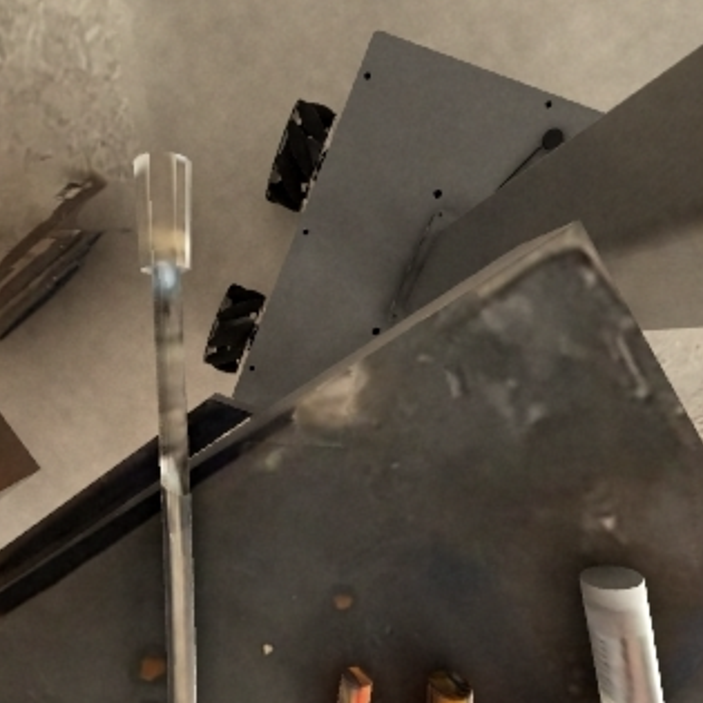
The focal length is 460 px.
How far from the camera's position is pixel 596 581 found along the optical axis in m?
0.20

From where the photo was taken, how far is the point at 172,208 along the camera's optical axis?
0.564 ft

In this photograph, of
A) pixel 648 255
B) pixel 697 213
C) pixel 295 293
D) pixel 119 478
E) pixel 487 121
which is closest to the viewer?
pixel 119 478

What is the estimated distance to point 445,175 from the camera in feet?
2.78

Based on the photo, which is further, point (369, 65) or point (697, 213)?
point (369, 65)

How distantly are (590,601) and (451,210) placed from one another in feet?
2.35

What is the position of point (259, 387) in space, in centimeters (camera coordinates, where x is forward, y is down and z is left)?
(78.2, 6.8, 17.7)

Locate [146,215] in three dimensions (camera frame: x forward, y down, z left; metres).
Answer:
(0.170, -0.049, 0.081)

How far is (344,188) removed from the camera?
0.82 m

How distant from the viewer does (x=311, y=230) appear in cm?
80.4

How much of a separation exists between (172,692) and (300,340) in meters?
0.66

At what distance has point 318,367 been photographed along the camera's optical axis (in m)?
0.80

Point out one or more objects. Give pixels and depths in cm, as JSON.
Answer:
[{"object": "long metal rod", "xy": [170, 170], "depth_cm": 17.2}]

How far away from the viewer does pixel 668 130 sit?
1.279ft

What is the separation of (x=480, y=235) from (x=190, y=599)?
1.807 ft

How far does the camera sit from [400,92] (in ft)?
2.74

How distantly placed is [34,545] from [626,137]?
1.545ft

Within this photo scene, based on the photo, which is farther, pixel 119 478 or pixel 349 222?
pixel 349 222
